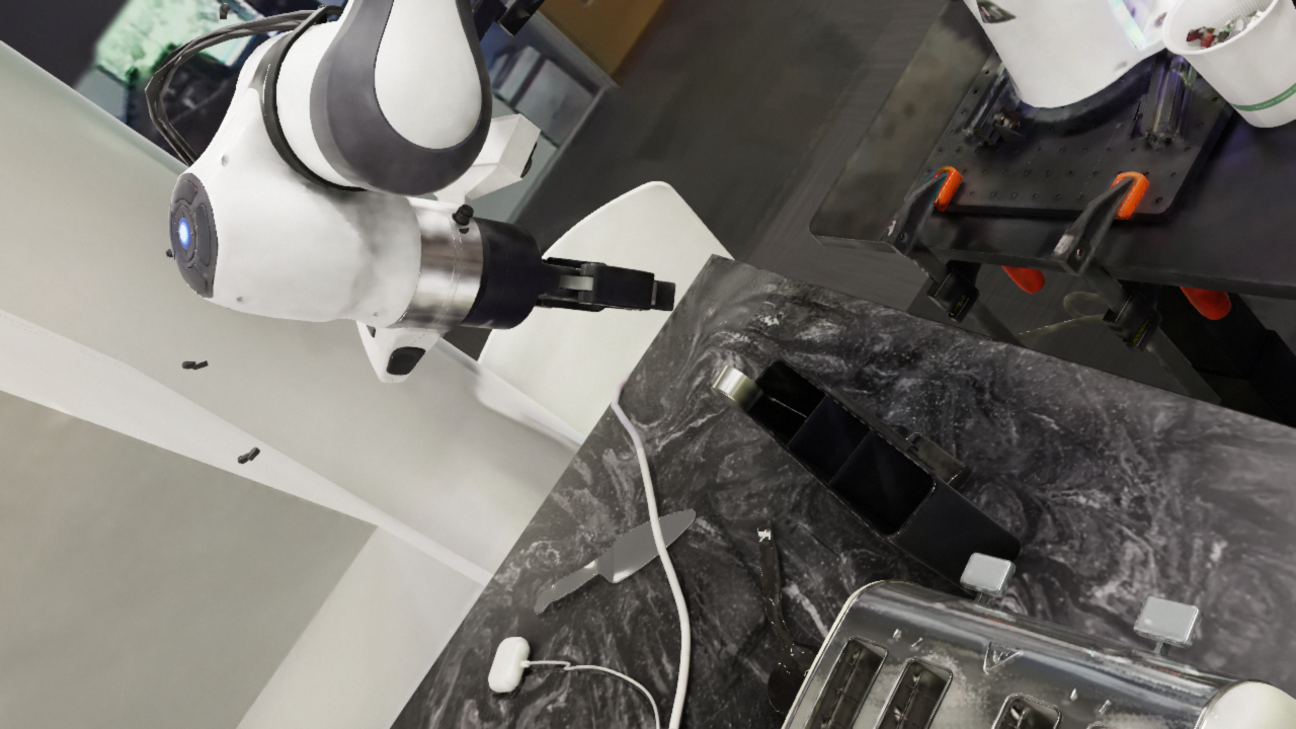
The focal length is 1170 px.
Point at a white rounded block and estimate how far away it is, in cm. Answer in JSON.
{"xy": [517, 655], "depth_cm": 125.9}
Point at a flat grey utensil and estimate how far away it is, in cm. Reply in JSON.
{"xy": [630, 558], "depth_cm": 123.2}
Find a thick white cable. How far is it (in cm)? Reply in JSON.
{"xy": [677, 596], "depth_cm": 113.2}
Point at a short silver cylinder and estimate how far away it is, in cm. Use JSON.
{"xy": [732, 387], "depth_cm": 101.0}
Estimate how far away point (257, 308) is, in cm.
68.3
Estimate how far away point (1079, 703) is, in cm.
59.3
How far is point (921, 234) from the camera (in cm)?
116.1
